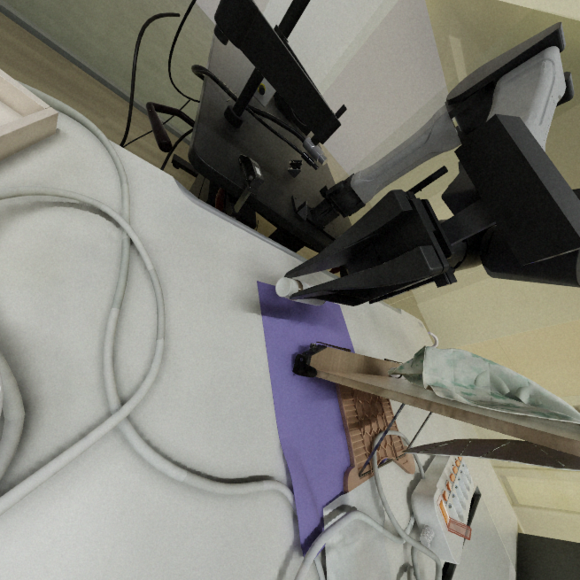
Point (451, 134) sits 0.370 metres from the camera.
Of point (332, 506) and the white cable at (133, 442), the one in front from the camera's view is the white cable at (133, 442).
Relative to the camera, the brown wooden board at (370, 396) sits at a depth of 0.427 metres.
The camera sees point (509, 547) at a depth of 0.609 metres.
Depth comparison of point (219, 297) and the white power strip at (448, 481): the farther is the white power strip at (448, 481).
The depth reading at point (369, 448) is 0.357 metres.
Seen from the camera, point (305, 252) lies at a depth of 2.134 metres.
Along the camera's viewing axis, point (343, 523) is 0.234 metres out.
